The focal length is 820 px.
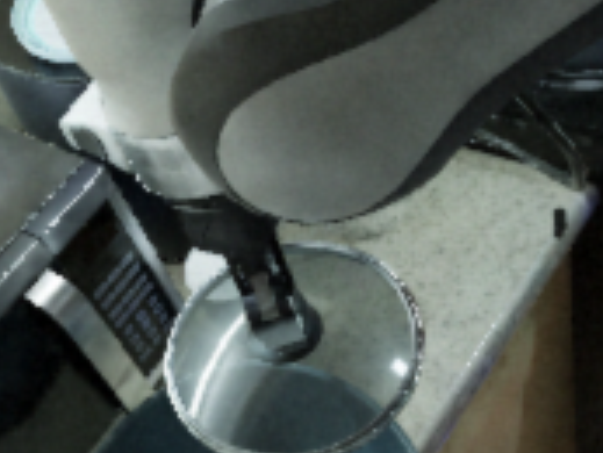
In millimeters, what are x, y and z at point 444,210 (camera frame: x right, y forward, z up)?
(147, 947, 18)

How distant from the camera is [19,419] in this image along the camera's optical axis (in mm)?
694

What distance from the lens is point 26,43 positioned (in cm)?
79.5

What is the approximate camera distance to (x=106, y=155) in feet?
1.493

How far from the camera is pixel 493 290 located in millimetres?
869

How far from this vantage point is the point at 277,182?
28.6cm

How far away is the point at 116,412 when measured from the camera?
2.638 ft

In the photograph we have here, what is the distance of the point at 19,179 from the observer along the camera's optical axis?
0.717 m

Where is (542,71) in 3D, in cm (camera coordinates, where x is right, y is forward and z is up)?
(7.1, 27.1, 4.8)

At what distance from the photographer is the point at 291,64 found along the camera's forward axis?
26.2cm
